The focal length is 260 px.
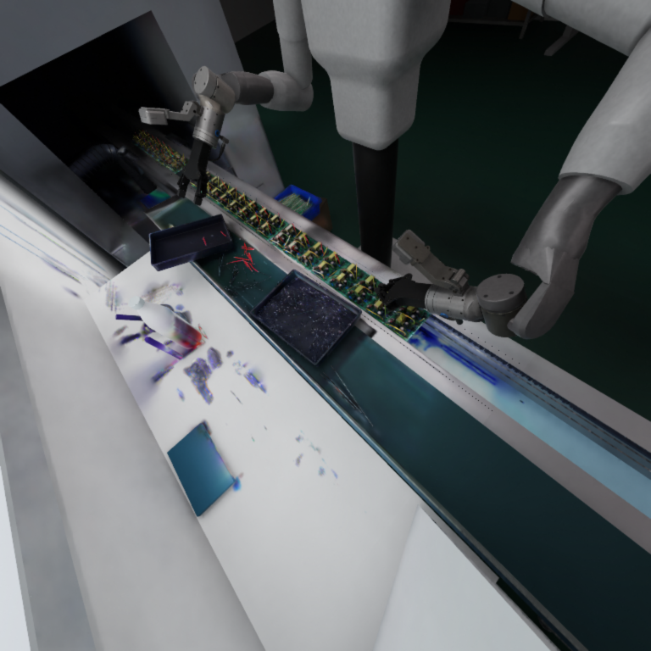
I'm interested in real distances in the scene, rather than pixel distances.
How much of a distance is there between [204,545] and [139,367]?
20.30 inches

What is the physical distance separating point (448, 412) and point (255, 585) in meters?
0.496

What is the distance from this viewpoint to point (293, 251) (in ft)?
2.601

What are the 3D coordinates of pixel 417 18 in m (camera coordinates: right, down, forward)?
(0.162, -0.542, 0.460)

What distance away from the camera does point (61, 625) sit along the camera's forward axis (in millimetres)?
277

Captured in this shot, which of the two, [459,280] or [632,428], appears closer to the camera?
[459,280]

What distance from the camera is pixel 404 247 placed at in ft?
1.368

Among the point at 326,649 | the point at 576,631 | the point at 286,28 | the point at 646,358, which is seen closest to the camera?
the point at 576,631

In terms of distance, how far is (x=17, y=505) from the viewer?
32.6 centimetres

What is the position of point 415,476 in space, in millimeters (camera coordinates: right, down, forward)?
(161, 269, 464)

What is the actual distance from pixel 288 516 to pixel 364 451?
0.203 m

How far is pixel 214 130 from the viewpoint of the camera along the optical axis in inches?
25.65

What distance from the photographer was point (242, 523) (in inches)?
21.63

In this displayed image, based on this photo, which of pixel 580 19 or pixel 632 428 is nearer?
pixel 580 19

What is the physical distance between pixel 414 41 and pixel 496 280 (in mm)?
483

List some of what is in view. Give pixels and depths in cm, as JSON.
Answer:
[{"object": "teal box", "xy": [194, 477], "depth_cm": 59.7}, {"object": "dark tray", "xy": [293, 275], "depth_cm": 71.0}, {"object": "bottle", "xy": [169, 328], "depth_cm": 67.6}, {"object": "green circuit board panel", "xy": [244, 211], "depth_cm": 90.6}]

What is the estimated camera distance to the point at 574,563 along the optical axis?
381mm

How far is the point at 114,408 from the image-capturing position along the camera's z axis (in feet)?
2.077
